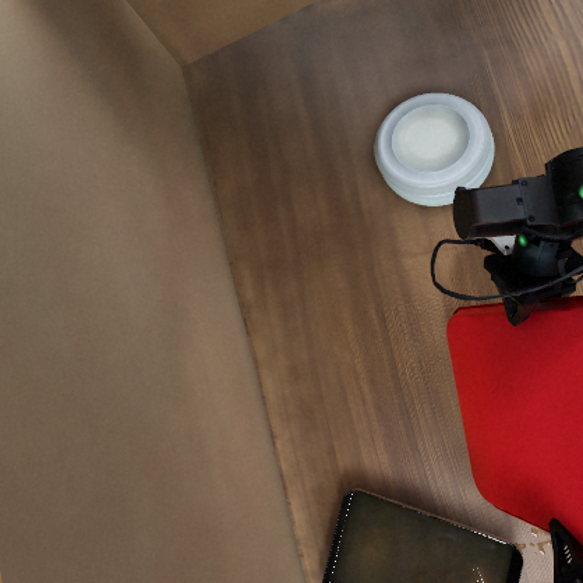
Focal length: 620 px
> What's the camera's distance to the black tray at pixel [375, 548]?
1062 millimetres
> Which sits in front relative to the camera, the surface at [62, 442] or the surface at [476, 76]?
the surface at [62, 442]
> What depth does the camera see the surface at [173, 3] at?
981 millimetres
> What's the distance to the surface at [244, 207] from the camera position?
1137 millimetres
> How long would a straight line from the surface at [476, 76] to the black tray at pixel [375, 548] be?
800 millimetres
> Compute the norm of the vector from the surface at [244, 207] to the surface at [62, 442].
730 millimetres
